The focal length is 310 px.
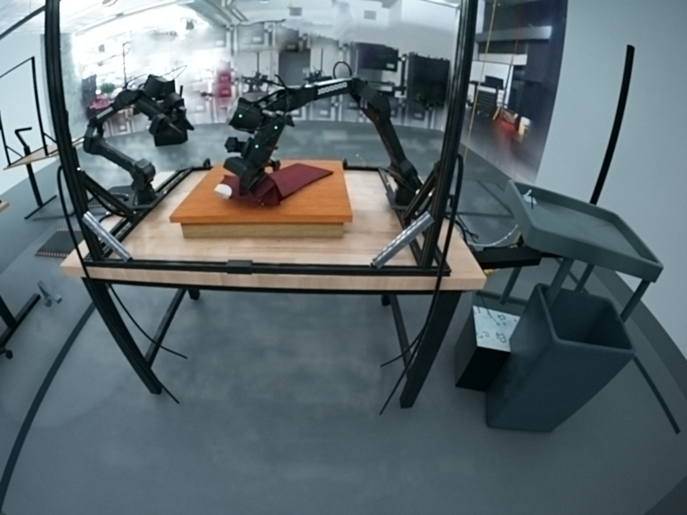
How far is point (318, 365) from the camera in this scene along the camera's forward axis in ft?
4.405

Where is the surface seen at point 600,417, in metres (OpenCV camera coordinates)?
(1.310, 0.815, 1.014)

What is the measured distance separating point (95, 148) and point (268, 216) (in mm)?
725

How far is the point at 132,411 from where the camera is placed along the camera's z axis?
100.2cm

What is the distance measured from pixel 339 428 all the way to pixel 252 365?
49.3cm

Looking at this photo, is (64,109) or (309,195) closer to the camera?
(64,109)

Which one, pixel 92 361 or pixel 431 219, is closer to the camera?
pixel 431 219

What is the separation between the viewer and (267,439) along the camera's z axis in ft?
3.345

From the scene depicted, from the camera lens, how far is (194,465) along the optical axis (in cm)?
87.4

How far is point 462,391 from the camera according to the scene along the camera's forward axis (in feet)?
4.045

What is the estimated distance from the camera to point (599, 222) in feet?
3.364

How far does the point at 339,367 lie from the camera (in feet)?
4.395

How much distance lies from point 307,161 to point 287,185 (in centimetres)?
28.4

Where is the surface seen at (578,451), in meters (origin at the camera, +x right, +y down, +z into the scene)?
(1.067, 0.880, 0.897)

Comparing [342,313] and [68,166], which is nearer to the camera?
[68,166]

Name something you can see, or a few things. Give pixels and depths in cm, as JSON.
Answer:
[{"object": "bin", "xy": [539, 373], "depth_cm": 81.2}]

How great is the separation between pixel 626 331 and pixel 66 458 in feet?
7.477

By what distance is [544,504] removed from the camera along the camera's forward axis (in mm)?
736
